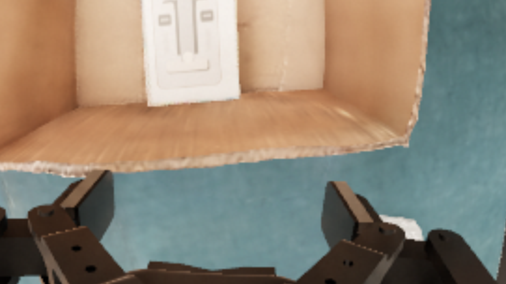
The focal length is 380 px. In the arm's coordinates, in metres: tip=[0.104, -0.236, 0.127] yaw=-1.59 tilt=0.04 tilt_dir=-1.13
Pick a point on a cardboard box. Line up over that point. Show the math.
Cardboard box: pixel (316, 56)
Going straight down, the gripper lands at: (218, 109)
Error right in the image ≈ 0.082 m
Error up in the image ≈ 0.051 m
Image right, in the arm's axes = (cos(yaw), sin(yaw)) = (cos(-1.59), sin(-1.59)) = (-0.019, -1.000)
Image up, in the arm's axes = (-sin(yaw), cos(yaw)) = (1.000, -0.019)
Move = error right × image right + error up × image up = 0.082 × (-0.019, -1.000) + 0.051 × (1.000, -0.019) = (0.049, -0.083) m
Goal = tip + move = (0.104, -0.236) + (0.049, -0.083) = (0.153, -0.319) m
Distance to move = √(0.049² + (-0.083)²) = 0.096 m
Already lined up (within 0.02 m)? 0.096 ≥ 0.02, so no
